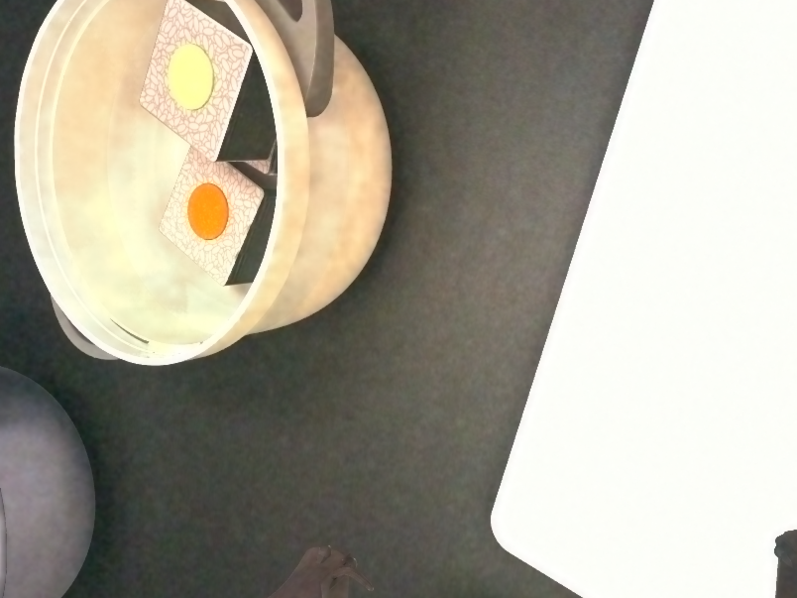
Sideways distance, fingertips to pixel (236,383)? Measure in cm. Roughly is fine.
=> Left 11 cm.
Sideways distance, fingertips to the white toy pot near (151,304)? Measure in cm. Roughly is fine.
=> Left 13 cm.
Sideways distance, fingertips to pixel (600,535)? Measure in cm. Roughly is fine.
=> Right 2 cm.
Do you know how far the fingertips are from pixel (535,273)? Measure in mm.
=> Approximately 128 mm.
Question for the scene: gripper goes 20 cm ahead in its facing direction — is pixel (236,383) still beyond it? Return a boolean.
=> False
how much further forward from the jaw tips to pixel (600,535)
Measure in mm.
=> Approximately 72 mm.
